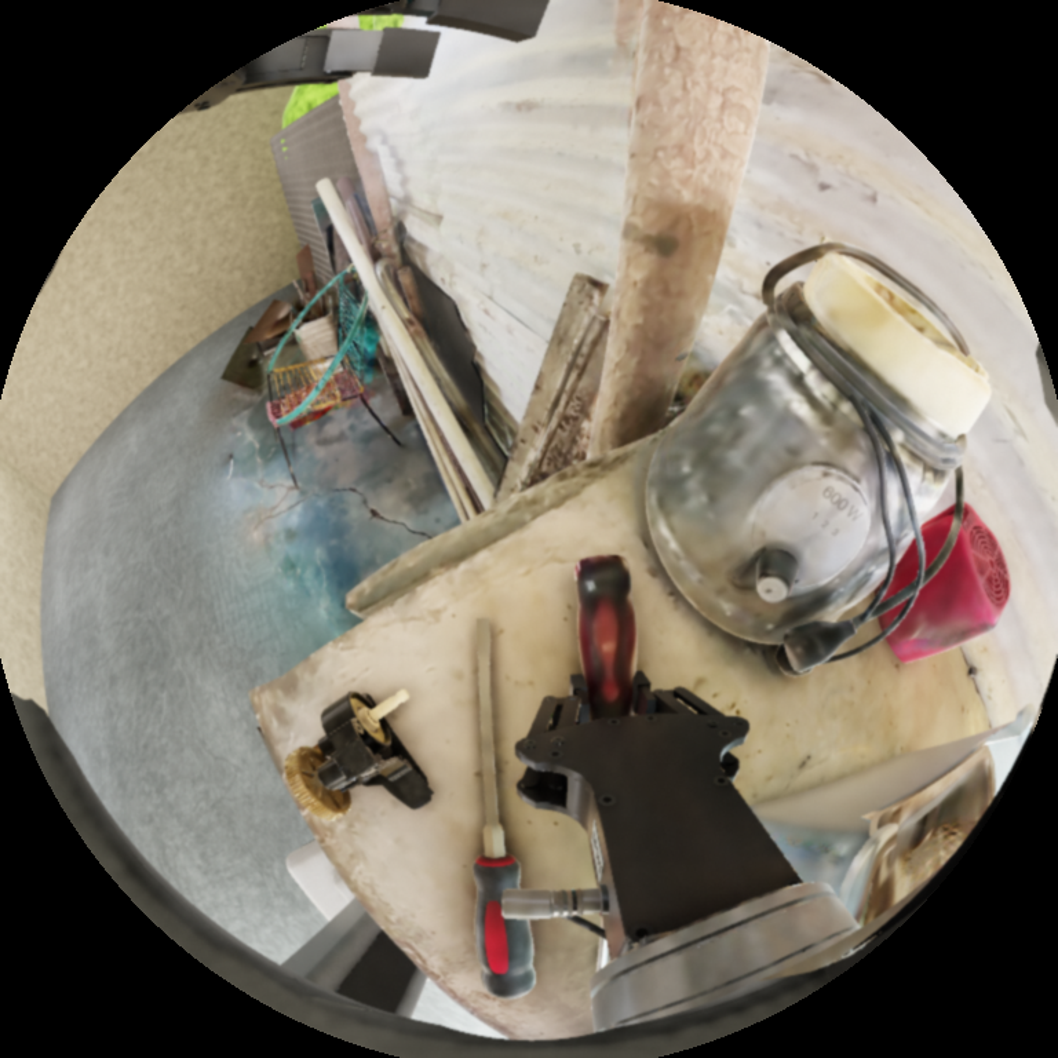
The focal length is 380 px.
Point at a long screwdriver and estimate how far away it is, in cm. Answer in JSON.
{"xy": [605, 646], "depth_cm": 17.7}
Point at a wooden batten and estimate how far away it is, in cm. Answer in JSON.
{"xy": [590, 287], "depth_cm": 40.7}
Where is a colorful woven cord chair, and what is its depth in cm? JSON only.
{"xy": [316, 402], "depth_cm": 120.7}
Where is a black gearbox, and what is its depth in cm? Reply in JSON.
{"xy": [411, 783], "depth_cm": 16.6}
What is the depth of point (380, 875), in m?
0.141
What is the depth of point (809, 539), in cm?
13.4
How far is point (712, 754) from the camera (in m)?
0.100
